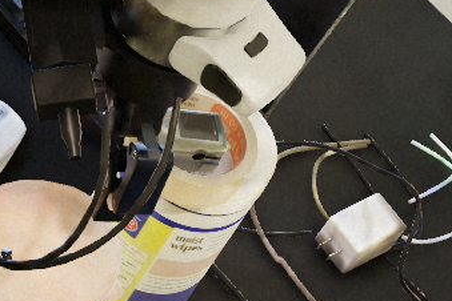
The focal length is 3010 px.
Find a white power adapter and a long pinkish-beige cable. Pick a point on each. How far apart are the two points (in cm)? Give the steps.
White power adapter: at (362, 223), depth ≈ 250.6 cm
Long pinkish-beige cable: at (300, 287), depth ≈ 248.2 cm
Gap in the image plane ≈ 7.3 cm
Depth gap = 250.6 - 248.2 = 2.4 cm
Distance = √(gap in the image plane² + depth gap²) = √(7.3² + 2.4²) = 7.7 cm
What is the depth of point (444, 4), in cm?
289.3
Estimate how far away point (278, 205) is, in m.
2.53
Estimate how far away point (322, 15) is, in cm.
238.6
